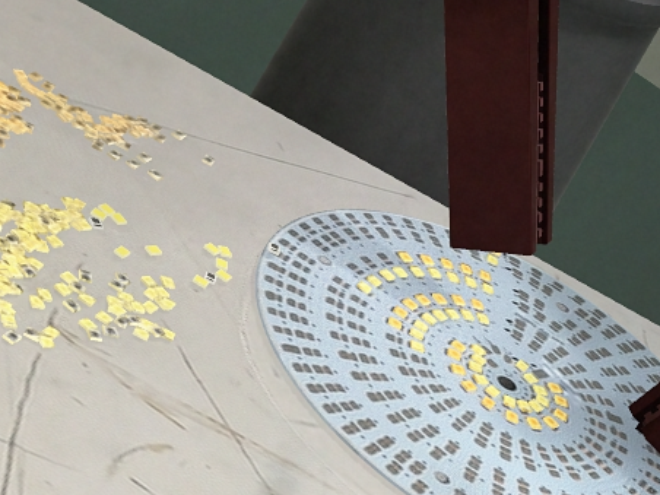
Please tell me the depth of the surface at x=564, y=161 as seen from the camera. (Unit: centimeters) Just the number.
96.7
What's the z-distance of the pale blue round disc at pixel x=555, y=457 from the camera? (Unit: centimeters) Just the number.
49.6
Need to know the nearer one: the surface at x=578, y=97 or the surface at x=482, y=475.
surface at x=482, y=475
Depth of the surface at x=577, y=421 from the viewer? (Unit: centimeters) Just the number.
51.6
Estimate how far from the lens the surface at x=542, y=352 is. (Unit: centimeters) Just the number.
53.7
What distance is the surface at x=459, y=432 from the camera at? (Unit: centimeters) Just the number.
48.4
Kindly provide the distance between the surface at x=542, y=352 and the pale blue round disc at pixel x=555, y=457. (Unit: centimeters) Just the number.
4.7
